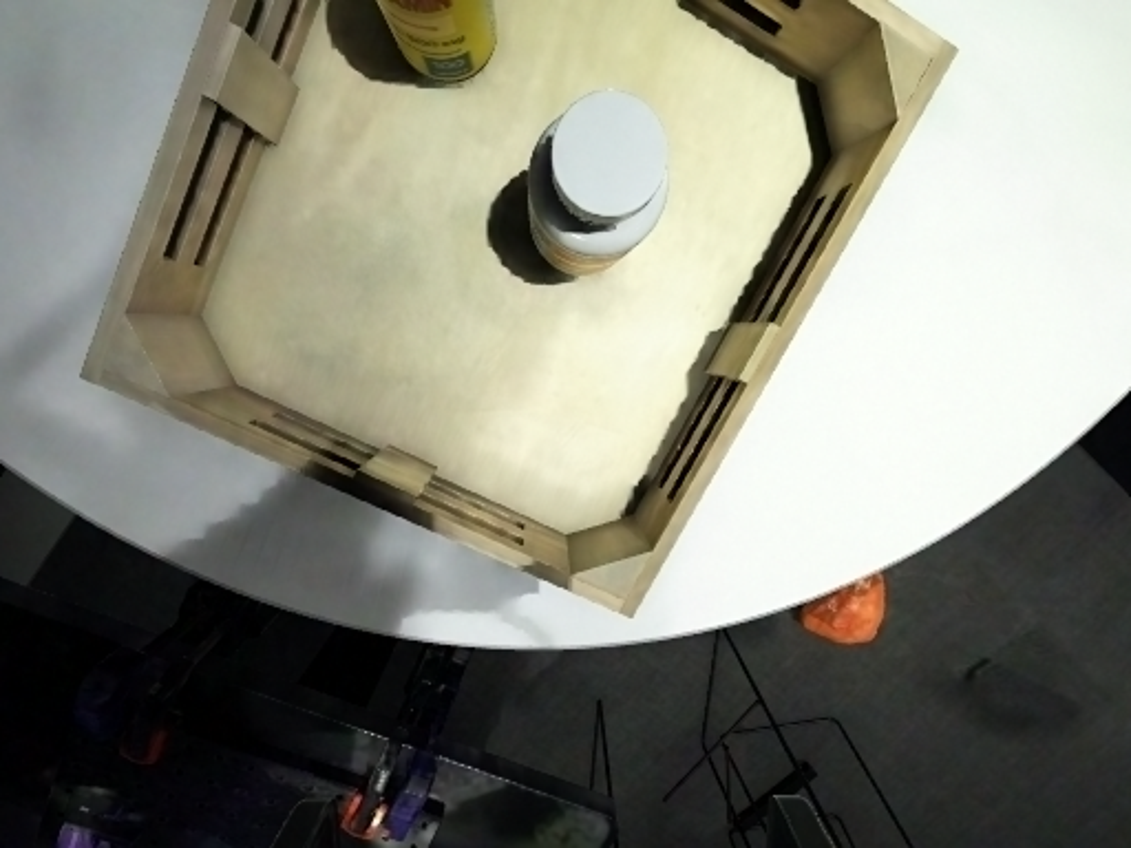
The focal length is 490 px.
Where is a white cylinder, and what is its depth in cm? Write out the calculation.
Pixel: (619, 144)
Edges: (563, 200), (653, 110)
Span in pixels = √((653 - 563)² + (200 - 110)²) = 127 px
Real span ≈ 4.1 cm
Distance from the camera = focal length × real span / span in pixels = 490 × 4.1 / 127 = 15.8 cm
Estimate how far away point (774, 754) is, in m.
1.648
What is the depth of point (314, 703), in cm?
41.4
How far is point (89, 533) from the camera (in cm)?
141.5
